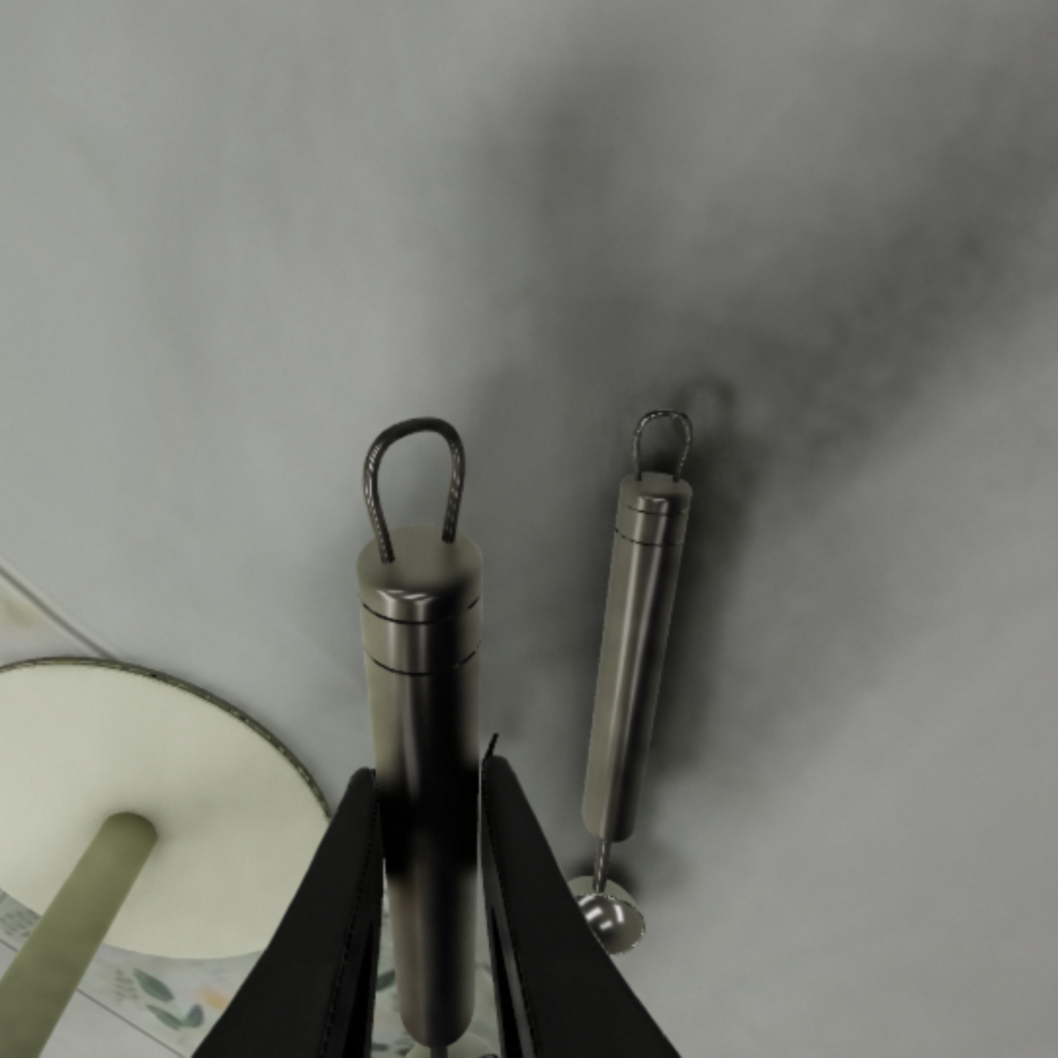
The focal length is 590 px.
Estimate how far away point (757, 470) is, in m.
0.136
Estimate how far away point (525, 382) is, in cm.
13.2
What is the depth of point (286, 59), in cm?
11.2
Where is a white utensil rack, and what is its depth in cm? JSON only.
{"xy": [155, 865], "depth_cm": 20.9}
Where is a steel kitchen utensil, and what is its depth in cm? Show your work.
Location: (433, 830)
Opposite edges: (371, 740), (478, 736)
Apparent size = sqrt((478 - 371)^2 + (740 - 736)^2) = 107 px
True size ≈ 1.4 cm
Distance from the camera = focal length * true size / apparent size = 590 * 1.4 / 107 = 7.7 cm
